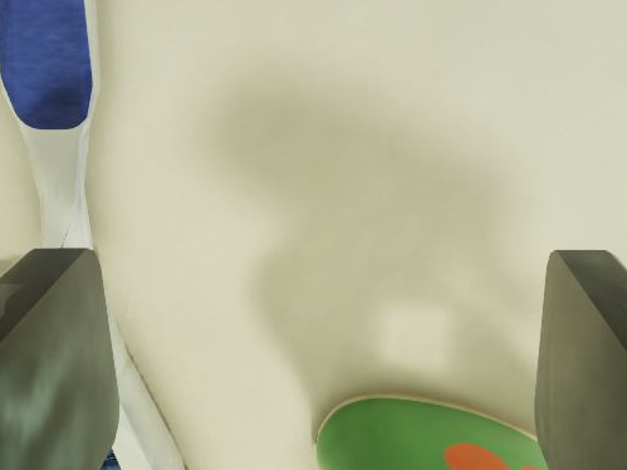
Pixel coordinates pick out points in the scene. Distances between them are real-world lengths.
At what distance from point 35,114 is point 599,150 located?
0.165 meters

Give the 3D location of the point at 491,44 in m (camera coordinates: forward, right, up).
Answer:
(0.249, 0.053, 0.056)

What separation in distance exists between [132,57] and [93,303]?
0.175 metres

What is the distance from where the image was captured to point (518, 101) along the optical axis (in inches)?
9.99

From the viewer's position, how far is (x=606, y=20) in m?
0.248

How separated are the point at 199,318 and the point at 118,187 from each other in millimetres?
48

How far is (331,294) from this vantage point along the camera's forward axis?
10.58 inches

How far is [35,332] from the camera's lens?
7.1 centimetres

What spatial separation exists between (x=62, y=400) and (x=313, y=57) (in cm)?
18.7

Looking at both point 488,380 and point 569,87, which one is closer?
point 569,87

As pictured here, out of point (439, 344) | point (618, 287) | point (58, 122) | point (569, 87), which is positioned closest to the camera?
point (618, 287)

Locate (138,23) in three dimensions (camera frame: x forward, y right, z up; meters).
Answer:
(0.245, -0.050, 0.060)

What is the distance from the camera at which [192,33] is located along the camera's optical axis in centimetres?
24.6

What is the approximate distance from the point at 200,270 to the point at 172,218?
19 mm

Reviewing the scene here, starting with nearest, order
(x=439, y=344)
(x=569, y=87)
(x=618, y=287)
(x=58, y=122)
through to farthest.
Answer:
1. (x=618, y=287)
2. (x=58, y=122)
3. (x=569, y=87)
4. (x=439, y=344)

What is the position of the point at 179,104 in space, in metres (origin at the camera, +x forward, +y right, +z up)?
(0.252, -0.039, 0.038)

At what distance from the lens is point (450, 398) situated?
0.919 feet

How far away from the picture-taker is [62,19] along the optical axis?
0.224m

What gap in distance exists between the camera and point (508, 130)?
25.6 centimetres

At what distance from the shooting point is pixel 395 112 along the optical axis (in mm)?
254

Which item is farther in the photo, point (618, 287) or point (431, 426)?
point (431, 426)

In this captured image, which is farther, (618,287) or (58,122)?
(58,122)

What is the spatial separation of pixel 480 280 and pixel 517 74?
0.215 feet
